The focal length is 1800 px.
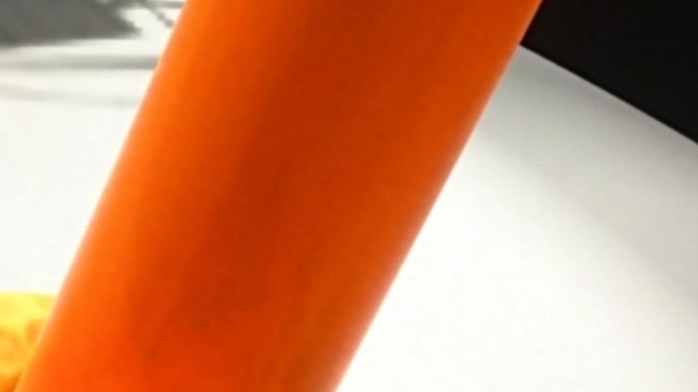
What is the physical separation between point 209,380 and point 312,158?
0.032m

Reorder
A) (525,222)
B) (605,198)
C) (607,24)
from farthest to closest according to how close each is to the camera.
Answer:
(607,24)
(605,198)
(525,222)

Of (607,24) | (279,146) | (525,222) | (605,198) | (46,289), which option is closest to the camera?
(279,146)

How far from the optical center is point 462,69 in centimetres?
21.0

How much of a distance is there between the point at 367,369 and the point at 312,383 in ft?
1.082

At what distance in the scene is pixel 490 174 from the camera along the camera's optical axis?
792mm

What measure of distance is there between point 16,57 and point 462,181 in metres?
0.206

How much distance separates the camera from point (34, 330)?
0.261 meters

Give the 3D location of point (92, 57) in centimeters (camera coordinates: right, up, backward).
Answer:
(-10.0, 5.4, -69.8)

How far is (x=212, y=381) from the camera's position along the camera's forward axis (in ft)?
0.722

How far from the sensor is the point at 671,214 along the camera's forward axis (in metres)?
0.863

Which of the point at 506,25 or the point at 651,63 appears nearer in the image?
the point at 506,25

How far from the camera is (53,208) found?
557 millimetres

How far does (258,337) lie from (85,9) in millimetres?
546

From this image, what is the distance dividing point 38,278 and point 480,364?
0.161 m

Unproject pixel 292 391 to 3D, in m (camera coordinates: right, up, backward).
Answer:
(-0.007, -0.024, -0.225)

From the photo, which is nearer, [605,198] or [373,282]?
[373,282]

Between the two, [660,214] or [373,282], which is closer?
[373,282]

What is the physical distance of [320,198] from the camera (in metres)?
0.211

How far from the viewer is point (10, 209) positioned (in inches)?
21.38

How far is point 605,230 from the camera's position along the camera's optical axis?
0.794 m

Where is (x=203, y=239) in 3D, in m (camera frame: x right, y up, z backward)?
(-0.017, -0.005, -0.214)

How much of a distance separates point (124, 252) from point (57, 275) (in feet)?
0.993
